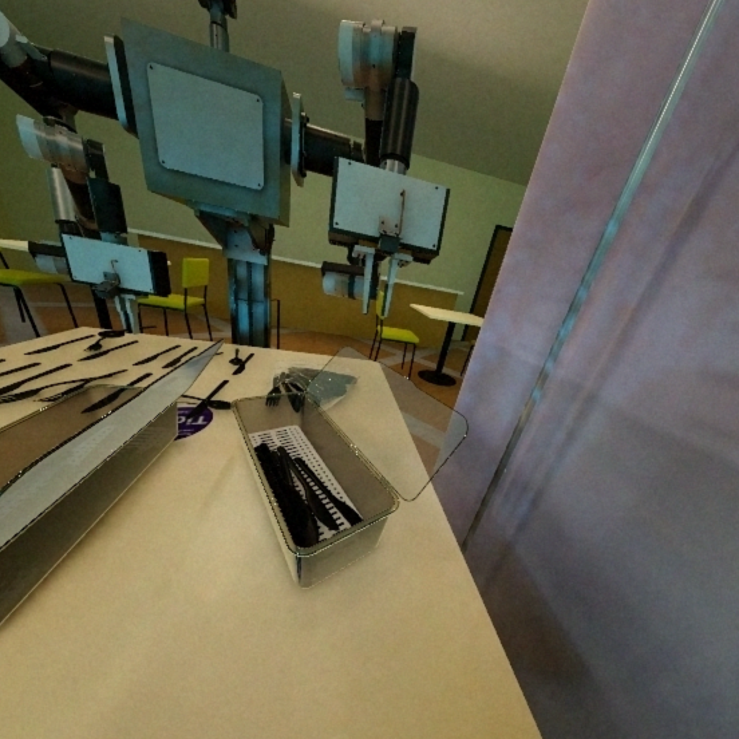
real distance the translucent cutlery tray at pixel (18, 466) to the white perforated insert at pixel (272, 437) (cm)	24.1
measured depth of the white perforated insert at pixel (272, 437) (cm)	39.9
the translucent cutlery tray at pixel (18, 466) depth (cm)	27.3
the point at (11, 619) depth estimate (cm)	18.1
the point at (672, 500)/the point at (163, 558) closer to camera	point at (163, 558)
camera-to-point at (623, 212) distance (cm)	34.6
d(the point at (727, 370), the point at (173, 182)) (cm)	104.9
